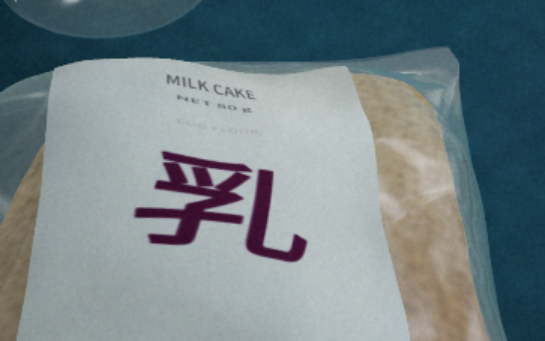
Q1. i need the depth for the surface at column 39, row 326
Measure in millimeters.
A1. 98

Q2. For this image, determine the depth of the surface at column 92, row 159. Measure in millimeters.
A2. 115

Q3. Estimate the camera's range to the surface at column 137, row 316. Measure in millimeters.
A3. 98

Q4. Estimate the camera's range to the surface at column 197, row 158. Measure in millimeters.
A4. 117

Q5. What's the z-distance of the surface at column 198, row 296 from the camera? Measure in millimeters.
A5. 99

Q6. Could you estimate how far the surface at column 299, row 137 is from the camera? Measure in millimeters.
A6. 123

